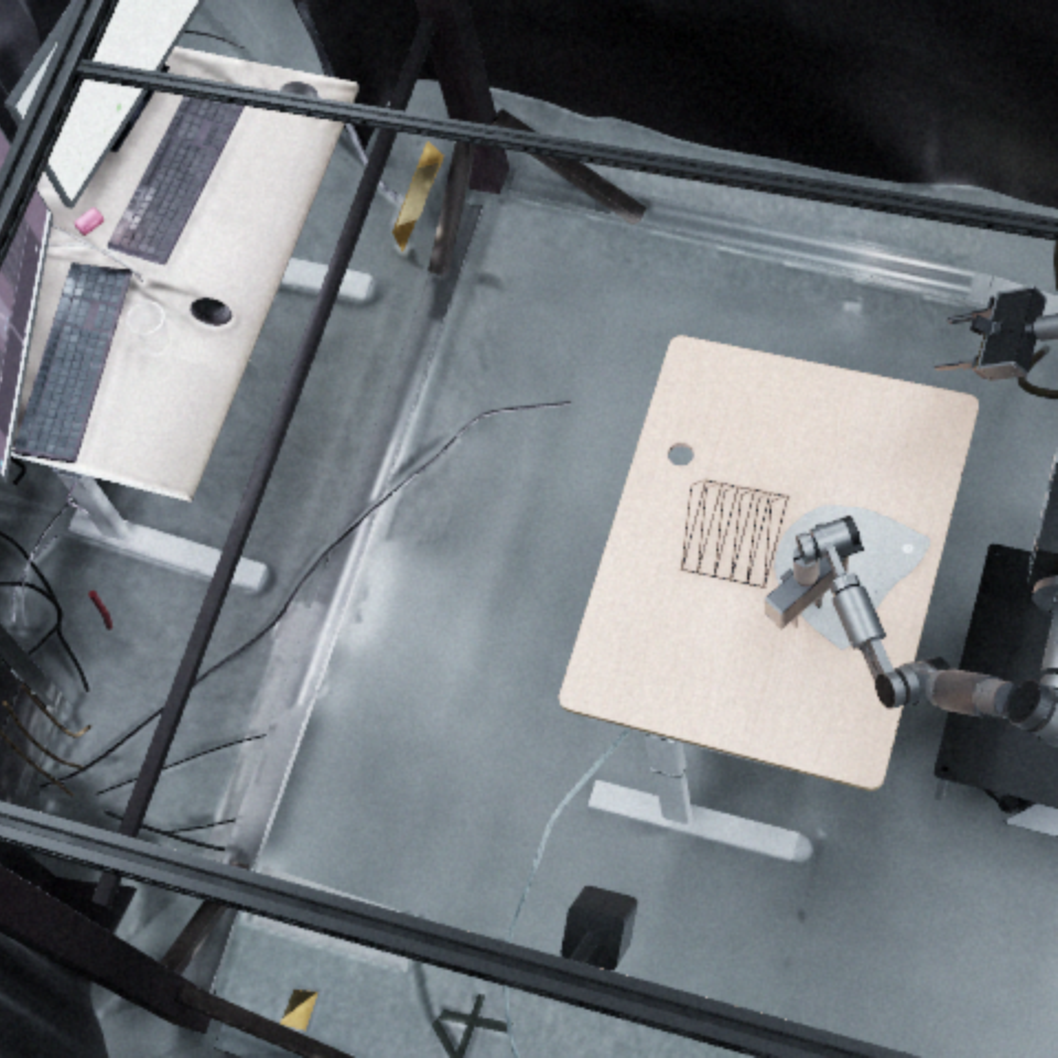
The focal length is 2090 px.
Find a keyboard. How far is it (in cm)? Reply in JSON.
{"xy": [80, 320], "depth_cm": 424.3}
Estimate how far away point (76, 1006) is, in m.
4.239
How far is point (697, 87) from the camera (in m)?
4.985
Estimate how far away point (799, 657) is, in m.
3.796
